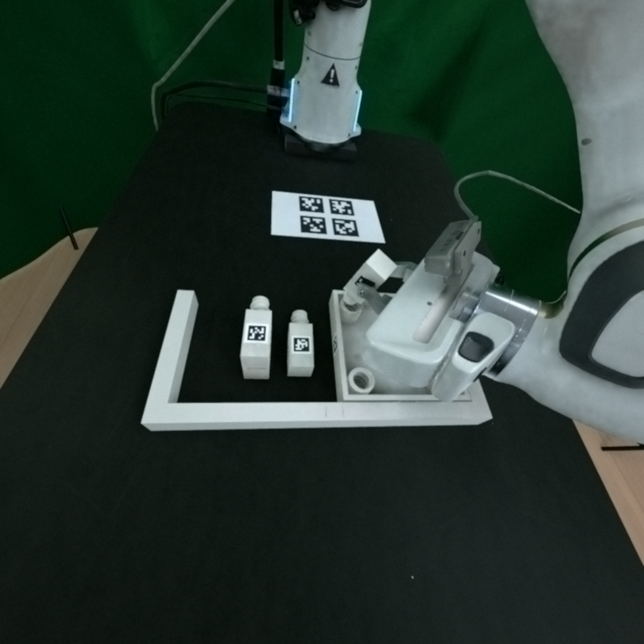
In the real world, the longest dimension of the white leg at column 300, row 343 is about 89 millimetres.
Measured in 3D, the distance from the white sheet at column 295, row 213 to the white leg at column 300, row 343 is 298 millimetres.
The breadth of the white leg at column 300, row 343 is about 31 millimetres.
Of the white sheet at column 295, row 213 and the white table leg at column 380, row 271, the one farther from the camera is the white sheet.
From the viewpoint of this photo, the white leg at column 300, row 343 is 365 millimetres away.
